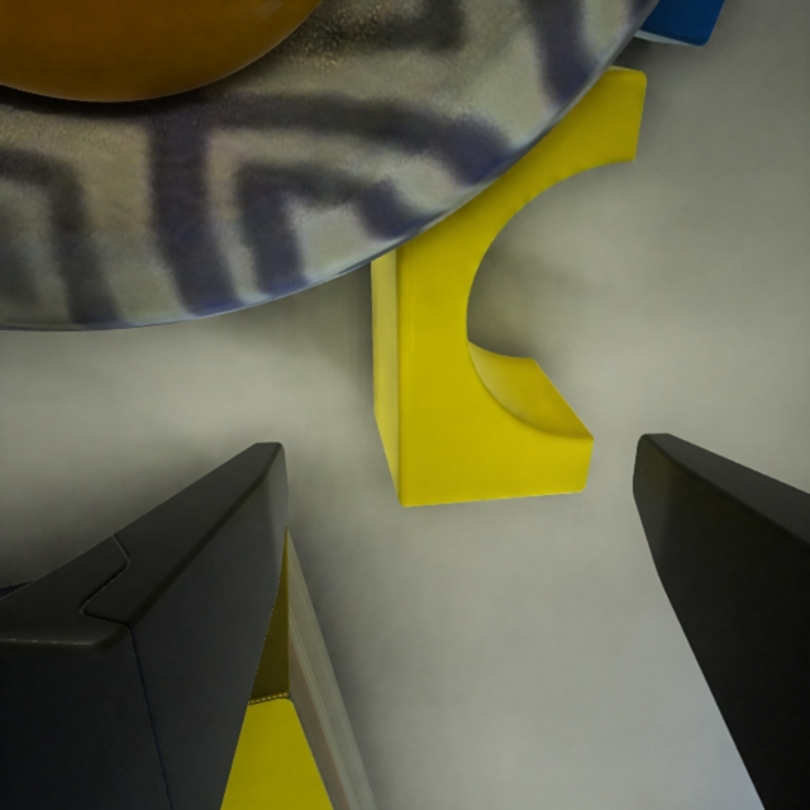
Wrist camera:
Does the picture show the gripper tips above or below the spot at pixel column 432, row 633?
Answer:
Above.
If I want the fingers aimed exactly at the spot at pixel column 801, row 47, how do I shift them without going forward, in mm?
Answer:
Right by 54 mm, then up by 59 mm.
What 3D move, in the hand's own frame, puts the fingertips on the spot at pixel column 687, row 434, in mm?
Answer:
Right by 50 mm, then down by 12 mm, then forward by 35 mm.
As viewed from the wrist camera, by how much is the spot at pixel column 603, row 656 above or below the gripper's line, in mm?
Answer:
Down by 76 mm.
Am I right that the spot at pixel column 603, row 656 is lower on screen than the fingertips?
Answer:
Yes.
